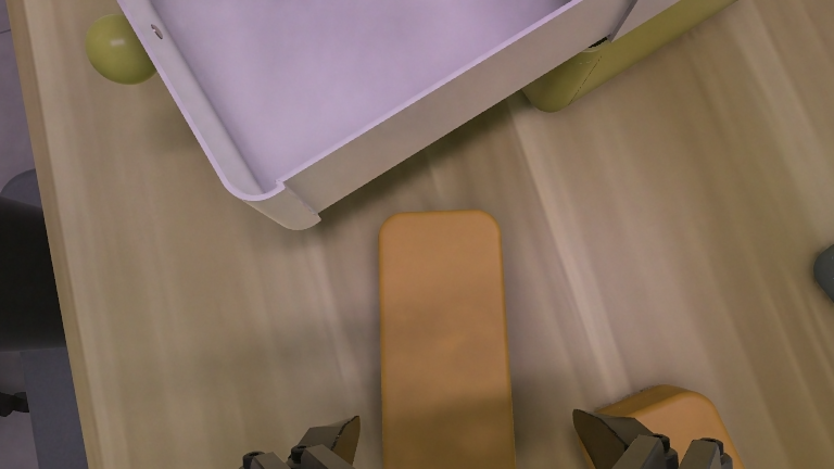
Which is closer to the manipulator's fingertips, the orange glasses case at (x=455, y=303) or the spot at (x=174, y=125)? the orange glasses case at (x=455, y=303)
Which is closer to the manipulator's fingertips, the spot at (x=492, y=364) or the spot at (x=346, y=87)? the spot at (x=492, y=364)
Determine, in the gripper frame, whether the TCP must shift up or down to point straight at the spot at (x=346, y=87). up
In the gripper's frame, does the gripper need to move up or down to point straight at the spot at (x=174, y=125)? up
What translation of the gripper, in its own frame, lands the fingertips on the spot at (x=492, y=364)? 0.7 inches right, 0.5 inches up, 1.7 inches forward
